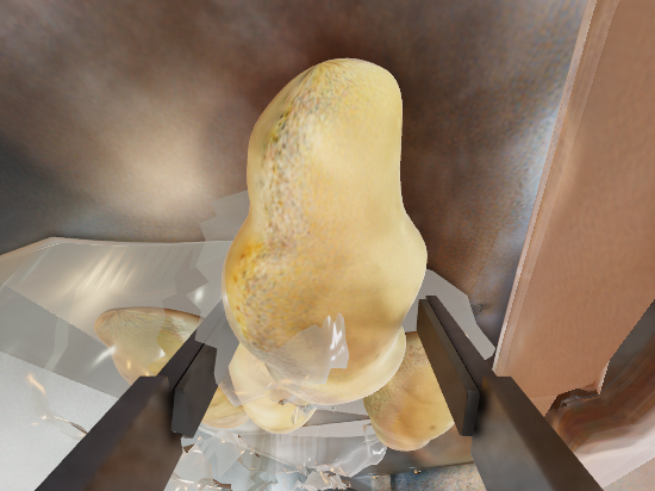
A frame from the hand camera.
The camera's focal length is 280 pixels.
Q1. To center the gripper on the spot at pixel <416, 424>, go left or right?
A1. right

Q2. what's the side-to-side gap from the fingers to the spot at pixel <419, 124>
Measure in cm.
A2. 3.2 to the right

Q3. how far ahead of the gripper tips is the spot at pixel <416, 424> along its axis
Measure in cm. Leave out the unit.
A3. 3.8

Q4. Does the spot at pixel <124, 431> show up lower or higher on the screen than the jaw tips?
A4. lower

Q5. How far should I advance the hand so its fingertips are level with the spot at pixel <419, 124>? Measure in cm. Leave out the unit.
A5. 1.1

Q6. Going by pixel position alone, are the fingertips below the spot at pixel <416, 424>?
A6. no

